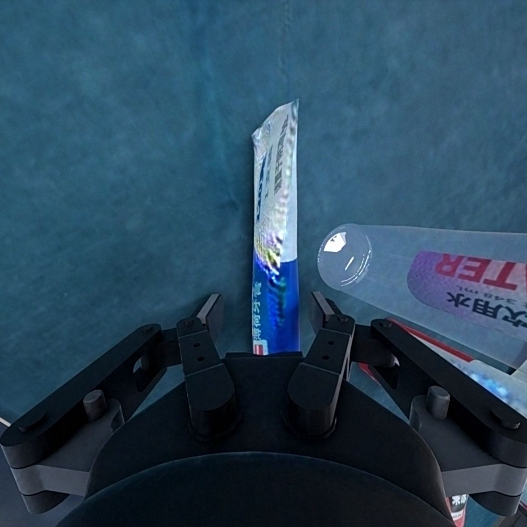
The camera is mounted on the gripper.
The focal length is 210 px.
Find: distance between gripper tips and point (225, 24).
~18 cm
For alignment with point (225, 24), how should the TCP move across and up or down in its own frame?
left by 3 cm, then up by 17 cm
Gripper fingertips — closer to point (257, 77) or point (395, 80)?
point (257, 77)
